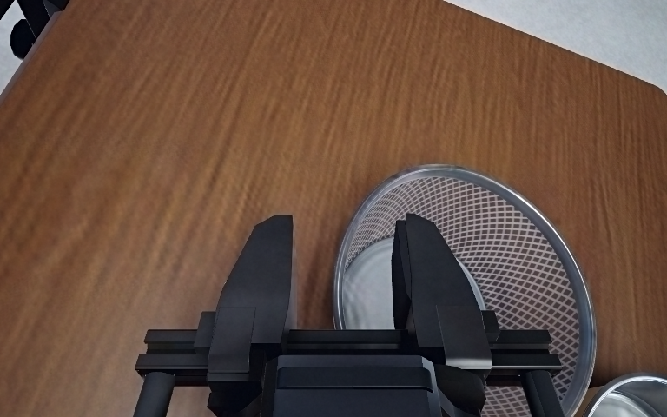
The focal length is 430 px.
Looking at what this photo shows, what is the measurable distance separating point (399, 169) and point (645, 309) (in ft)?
0.554

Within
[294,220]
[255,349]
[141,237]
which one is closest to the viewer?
[255,349]

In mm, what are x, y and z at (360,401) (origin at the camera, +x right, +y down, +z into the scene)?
(4, 30, 67)

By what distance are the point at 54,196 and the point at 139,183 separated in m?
0.035

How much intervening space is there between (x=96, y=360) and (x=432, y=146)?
20.0cm

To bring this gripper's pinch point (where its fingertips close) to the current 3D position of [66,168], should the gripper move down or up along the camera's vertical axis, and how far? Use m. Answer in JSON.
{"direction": "up", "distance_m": 0.026}

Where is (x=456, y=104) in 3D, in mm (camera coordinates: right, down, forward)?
(78, -66, 275)

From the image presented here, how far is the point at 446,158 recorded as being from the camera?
25.7 cm

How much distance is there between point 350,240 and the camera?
0.160 meters

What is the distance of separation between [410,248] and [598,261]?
0.643 feet

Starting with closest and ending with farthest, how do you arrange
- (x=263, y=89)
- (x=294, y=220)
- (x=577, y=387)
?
(x=577, y=387) → (x=294, y=220) → (x=263, y=89)

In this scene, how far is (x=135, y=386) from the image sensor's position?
0.570 feet

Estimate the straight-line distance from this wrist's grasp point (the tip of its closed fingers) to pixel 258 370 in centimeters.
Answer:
5.6

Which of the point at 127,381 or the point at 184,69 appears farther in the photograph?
the point at 184,69

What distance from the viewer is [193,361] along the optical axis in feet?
0.341

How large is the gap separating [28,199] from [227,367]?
0.148 metres

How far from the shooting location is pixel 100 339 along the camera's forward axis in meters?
0.176

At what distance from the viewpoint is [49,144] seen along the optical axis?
0.199 metres

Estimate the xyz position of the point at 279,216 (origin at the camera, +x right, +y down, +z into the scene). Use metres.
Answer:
(-0.017, 0.003, 0.134)

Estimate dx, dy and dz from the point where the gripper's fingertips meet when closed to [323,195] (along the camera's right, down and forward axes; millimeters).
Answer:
(-9, -15, 85)

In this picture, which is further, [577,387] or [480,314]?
[577,387]

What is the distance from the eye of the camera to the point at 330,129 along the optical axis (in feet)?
0.796

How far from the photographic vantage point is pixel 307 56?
0.842 feet

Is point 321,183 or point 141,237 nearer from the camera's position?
point 141,237

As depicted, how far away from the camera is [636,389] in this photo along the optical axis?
0.221 m

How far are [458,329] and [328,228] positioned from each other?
0.126 m

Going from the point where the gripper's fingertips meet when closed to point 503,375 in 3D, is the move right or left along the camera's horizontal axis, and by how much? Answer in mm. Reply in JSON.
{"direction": "right", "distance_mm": 39}
